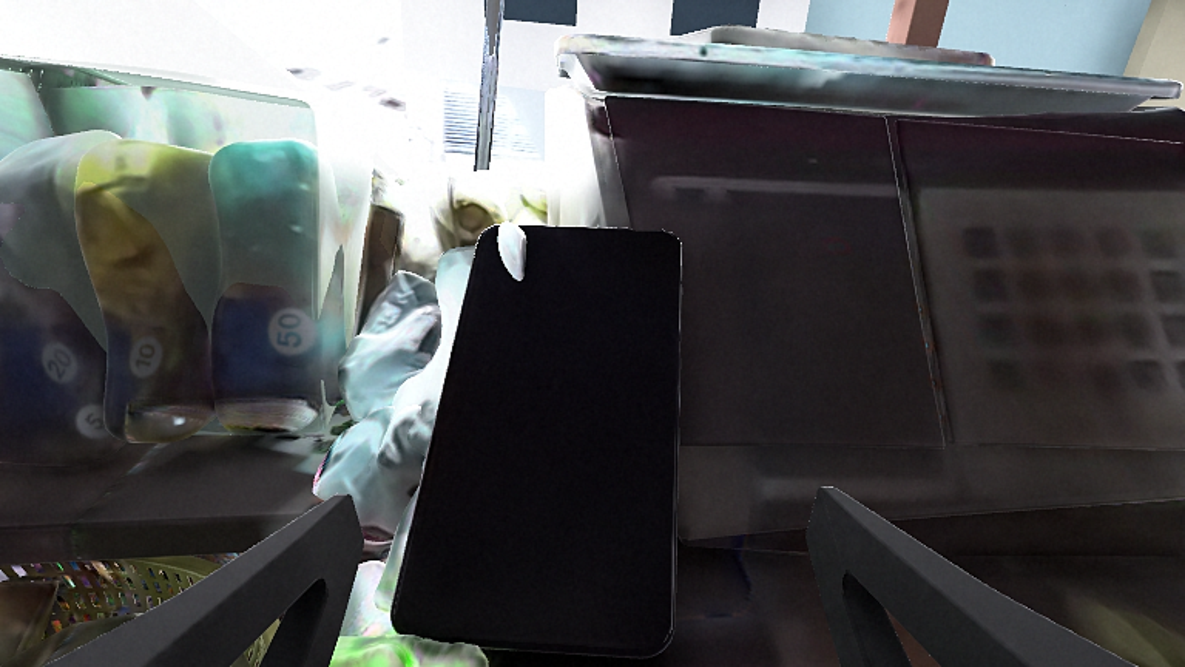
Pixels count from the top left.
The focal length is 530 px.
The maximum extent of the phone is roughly 0.14m.
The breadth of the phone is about 0.08m.
